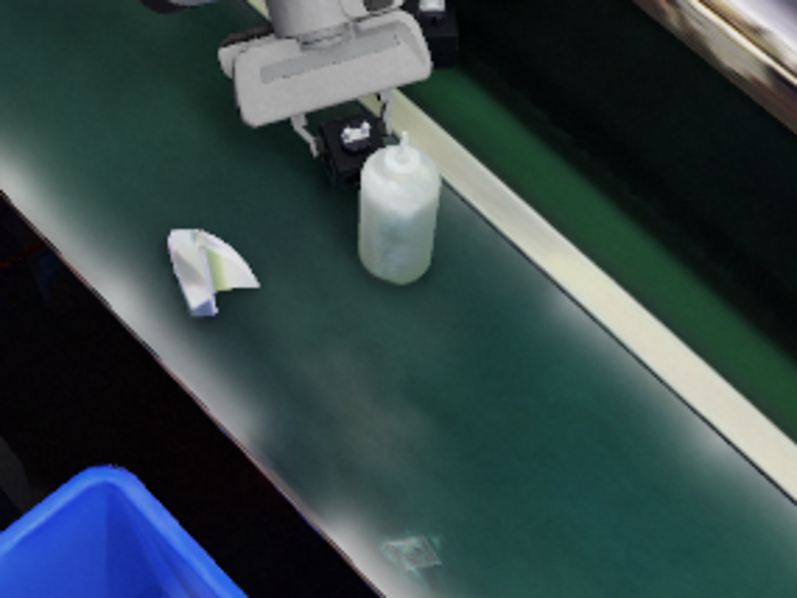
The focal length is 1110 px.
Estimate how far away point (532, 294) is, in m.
1.169
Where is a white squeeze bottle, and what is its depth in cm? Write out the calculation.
Location: (390, 210)
Opposite edges: (361, 214), (435, 216)
Size in the image = √((435 − 361)² + (216 − 214)²) = 74 px
True size ≈ 7.1 cm
Depth = focal length × true size ÷ size in the image = 1110 × 7.1 ÷ 74 = 106.5 cm
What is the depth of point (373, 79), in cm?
111.9
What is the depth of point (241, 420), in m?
1.065
